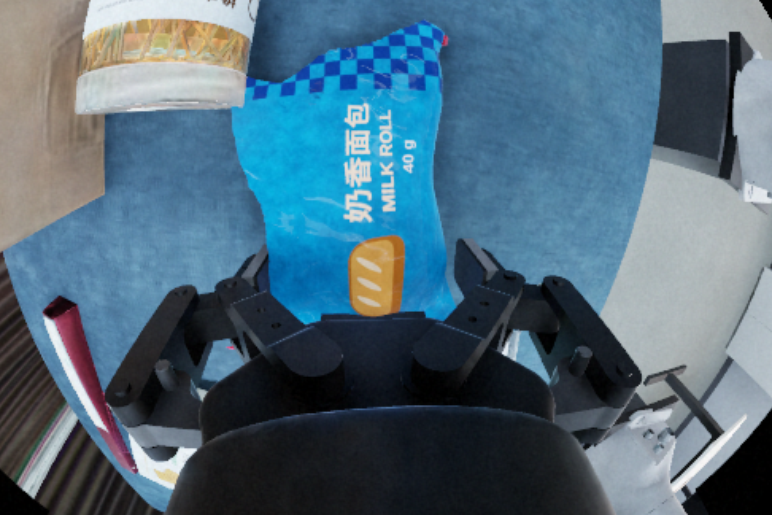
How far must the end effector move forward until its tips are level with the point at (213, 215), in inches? 1.0
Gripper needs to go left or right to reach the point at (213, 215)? left
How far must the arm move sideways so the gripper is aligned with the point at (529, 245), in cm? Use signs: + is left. -10.7
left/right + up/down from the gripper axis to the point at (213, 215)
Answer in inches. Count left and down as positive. (3.6, -0.6)
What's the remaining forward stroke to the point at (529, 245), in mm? 30
